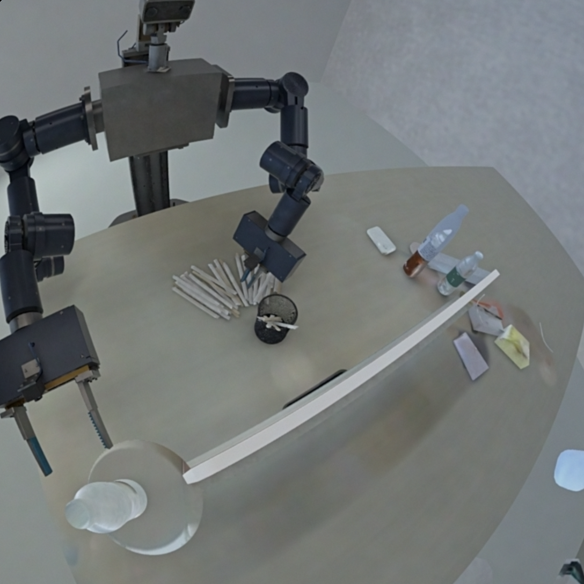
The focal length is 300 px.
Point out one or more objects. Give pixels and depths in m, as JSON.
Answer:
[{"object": "long narrow bar", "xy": [347, 392], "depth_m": 0.363}, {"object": "translucent water bottle", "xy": [118, 503], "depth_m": 0.233}, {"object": "green label water bottle", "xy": [452, 284], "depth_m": 0.917}, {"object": "pale lavender slab", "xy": [474, 359], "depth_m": 0.851}, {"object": "drink bottle", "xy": [432, 246], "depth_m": 0.838}, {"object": "yellow packet", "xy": [513, 339], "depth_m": 0.901}]

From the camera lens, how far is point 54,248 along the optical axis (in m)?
0.335

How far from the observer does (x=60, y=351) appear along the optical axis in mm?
267

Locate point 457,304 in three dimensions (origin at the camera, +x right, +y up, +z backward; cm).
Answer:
(31.4, -2.0, -50.6)

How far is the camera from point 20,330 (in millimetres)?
250

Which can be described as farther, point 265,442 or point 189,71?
point 189,71

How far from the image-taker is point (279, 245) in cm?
62.1

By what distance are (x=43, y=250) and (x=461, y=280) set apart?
108.5 centimetres

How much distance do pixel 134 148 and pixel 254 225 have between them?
1.274 ft

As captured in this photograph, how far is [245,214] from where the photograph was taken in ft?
2.079

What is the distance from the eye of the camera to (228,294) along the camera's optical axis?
75.8 centimetres

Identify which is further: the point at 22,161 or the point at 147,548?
the point at 22,161

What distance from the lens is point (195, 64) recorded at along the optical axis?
593 mm

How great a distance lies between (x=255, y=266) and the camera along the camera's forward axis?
0.649 meters

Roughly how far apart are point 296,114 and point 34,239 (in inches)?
27.96

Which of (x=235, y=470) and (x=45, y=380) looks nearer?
(x=45, y=380)

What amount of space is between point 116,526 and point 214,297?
1.918 ft

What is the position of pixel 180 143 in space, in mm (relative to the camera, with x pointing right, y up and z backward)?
(-299, 402, -697)
